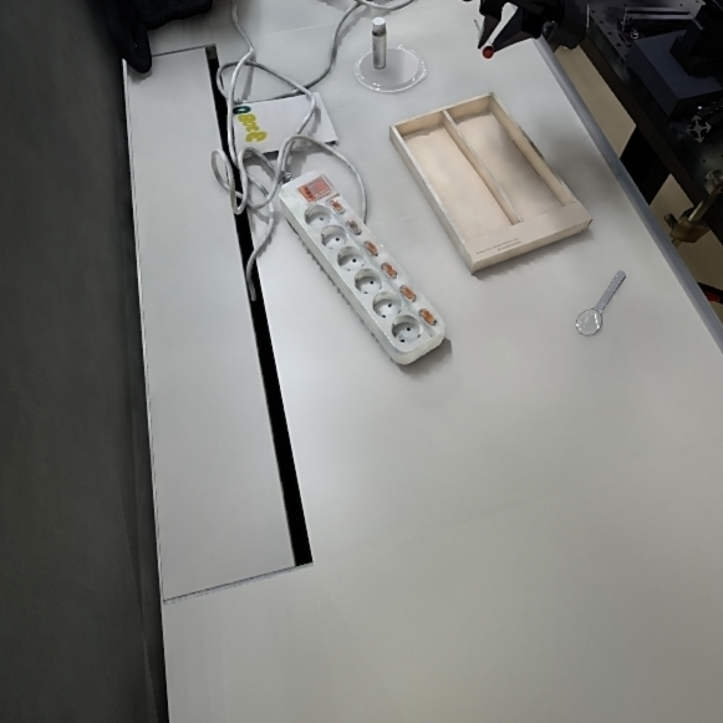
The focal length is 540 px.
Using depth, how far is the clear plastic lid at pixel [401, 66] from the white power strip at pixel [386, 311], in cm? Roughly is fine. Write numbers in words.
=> Fifty centimetres.
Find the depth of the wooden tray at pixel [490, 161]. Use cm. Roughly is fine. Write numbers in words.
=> Eighty-three centimetres.
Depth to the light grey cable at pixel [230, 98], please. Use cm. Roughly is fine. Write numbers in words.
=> Eighty-six centimetres.
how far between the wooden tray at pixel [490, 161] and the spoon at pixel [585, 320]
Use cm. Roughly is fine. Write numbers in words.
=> Thirty centimetres.
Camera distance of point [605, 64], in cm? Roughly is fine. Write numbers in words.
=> Ninety centimetres.
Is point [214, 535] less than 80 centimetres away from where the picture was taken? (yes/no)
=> Yes.
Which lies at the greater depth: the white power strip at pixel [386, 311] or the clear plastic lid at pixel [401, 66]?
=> The clear plastic lid.
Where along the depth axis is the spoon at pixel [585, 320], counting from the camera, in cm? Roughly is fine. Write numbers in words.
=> Seventy centimetres.
